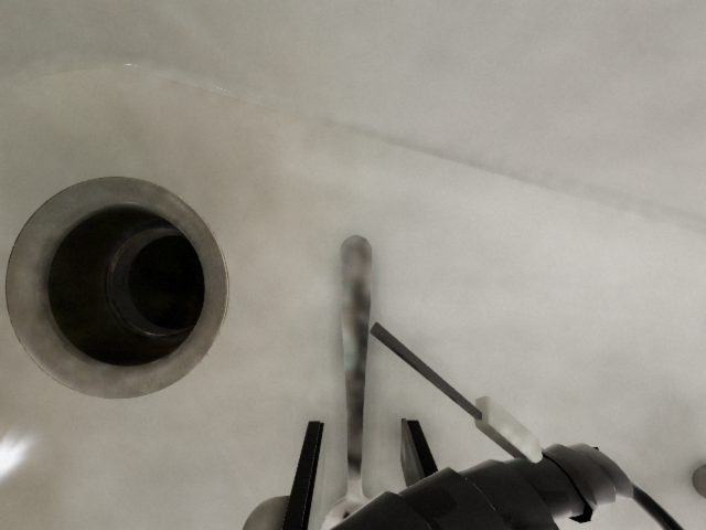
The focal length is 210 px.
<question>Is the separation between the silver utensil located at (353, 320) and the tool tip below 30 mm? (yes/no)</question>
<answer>no</answer>
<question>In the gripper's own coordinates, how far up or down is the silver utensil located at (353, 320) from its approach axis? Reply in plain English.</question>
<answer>In the tool frame, the vertical correction needed to align with the silver utensil located at (353, 320) is 52 mm up.</answer>
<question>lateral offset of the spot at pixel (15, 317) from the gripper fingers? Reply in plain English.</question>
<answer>With respect to the gripper tips, the lateral displacement of the spot at pixel (15, 317) is 183 mm left.</answer>
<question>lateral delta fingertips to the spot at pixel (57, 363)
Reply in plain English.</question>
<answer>The horizontal offset in the image from the tool tip to the spot at pixel (57, 363) is 162 mm left.</answer>
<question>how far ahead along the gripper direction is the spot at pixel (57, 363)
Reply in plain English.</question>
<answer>To be level with the spot at pixel (57, 363), the gripper must still advance 18 mm.</answer>
